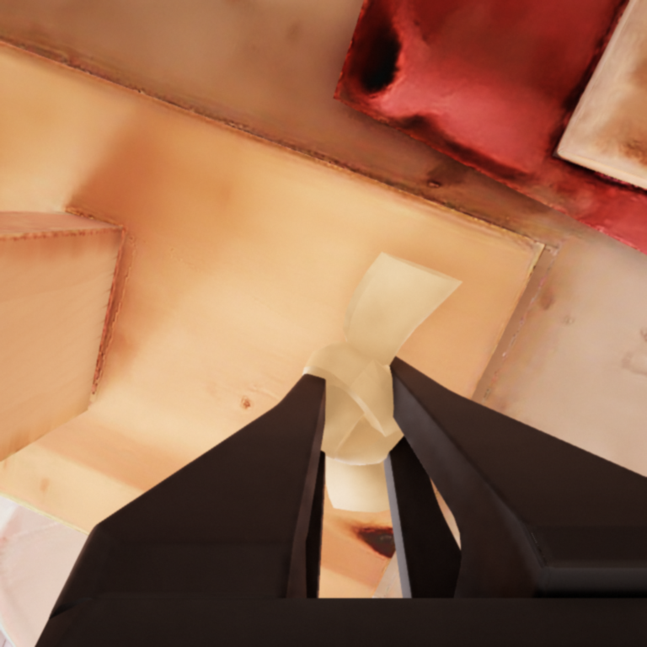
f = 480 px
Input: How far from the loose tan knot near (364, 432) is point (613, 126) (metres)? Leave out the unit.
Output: 0.09
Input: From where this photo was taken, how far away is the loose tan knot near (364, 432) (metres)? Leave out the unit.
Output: 0.10
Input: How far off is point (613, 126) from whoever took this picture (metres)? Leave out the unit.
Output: 0.11
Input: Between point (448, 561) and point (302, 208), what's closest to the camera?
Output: point (448, 561)
